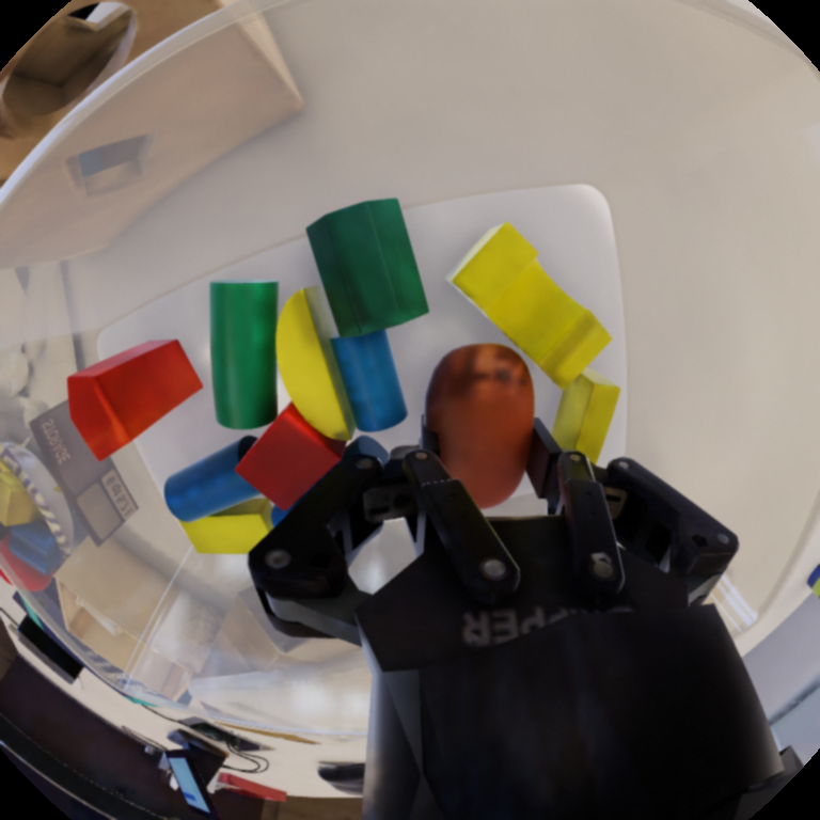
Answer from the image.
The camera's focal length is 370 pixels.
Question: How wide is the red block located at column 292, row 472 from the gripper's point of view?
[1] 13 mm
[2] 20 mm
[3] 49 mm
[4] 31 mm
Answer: 4

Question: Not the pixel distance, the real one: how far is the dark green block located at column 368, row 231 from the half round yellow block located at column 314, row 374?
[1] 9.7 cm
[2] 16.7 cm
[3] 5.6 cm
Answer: 3

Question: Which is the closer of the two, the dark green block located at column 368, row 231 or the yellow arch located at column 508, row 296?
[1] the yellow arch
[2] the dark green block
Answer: 2

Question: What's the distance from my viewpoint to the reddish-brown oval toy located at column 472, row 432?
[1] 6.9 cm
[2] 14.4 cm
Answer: 2

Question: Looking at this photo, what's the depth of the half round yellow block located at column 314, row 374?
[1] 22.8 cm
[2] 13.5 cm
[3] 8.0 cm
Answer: 2

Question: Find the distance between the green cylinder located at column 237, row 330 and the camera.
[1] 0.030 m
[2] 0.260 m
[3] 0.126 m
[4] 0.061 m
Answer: 3

